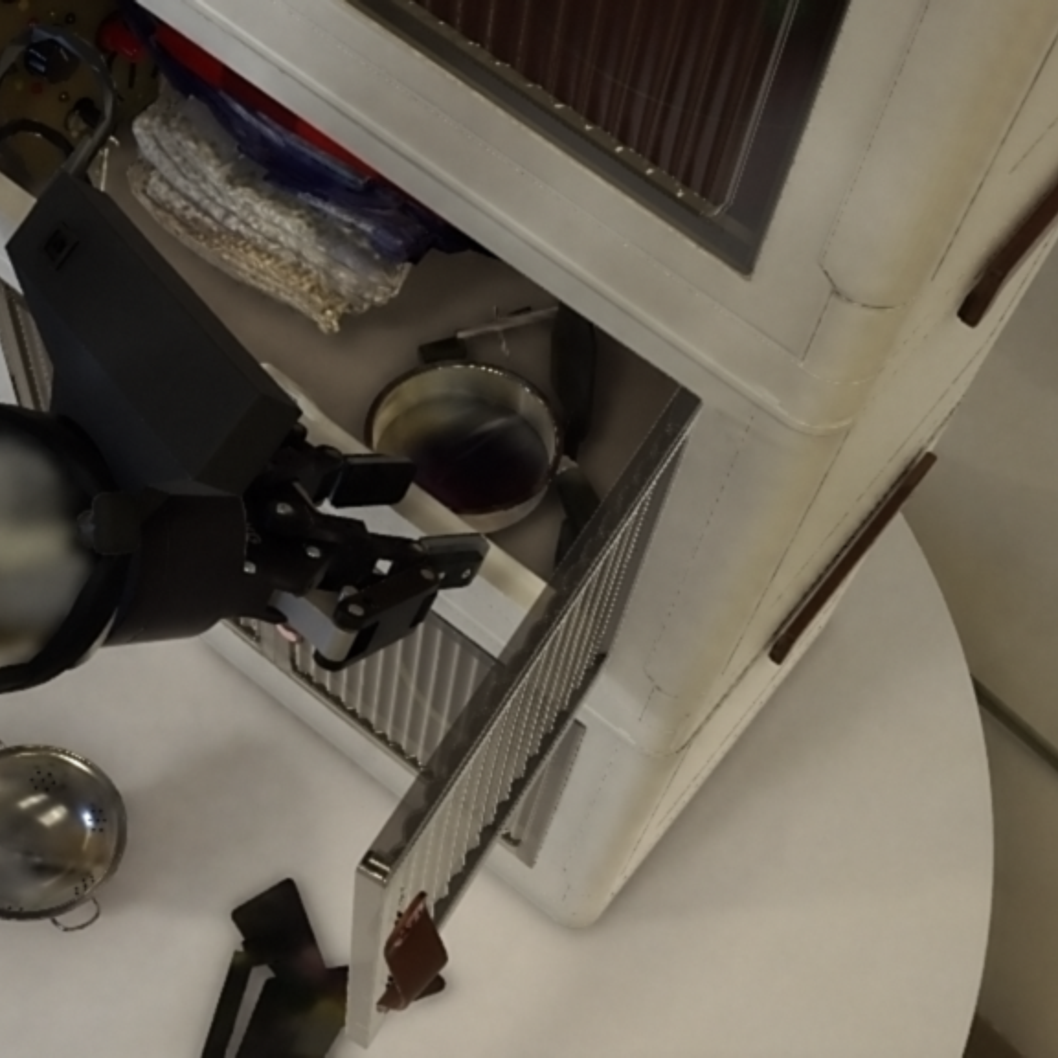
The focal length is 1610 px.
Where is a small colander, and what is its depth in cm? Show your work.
Pixel: (22, 867)
Edges: (0, 918), (56, 747)
Size in the image = √((56 − 0)² + (918 − 747)²) = 180 px
Physical size ≈ 10.0 cm
Depth = focal length × physical size ÷ size in the image = 1610 × 10.0 ÷ 180 = 89.4 cm
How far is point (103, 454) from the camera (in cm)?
52.0
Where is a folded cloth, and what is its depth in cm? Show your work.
Pixel: (232, 210)
Edges: (132, 125), (367, 308)
Size in the image = √((367 − 132)² + (308 − 125)²) = 298 px
Physical size ≈ 13.9 cm
Depth = focal length × physical size ÷ size in the image = 1610 × 13.9 ÷ 298 = 75.1 cm
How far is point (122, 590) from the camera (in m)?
0.51
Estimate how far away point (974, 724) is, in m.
1.06
